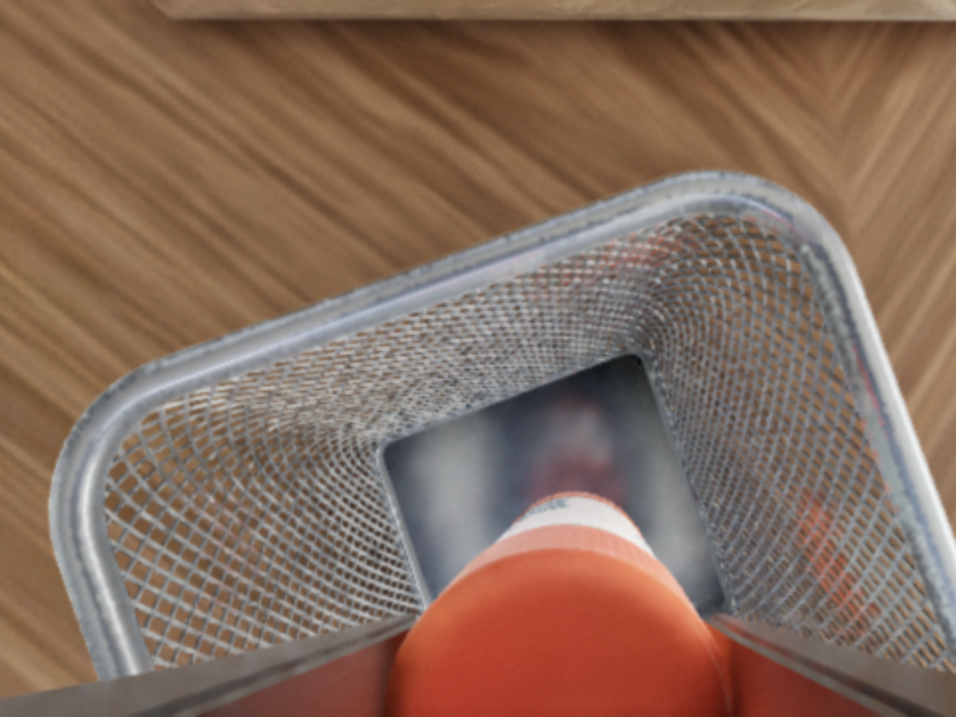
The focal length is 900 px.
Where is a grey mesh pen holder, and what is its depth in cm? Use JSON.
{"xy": [564, 441], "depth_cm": 21.2}
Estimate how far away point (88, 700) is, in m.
0.038
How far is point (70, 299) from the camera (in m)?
0.214
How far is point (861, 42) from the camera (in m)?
0.218
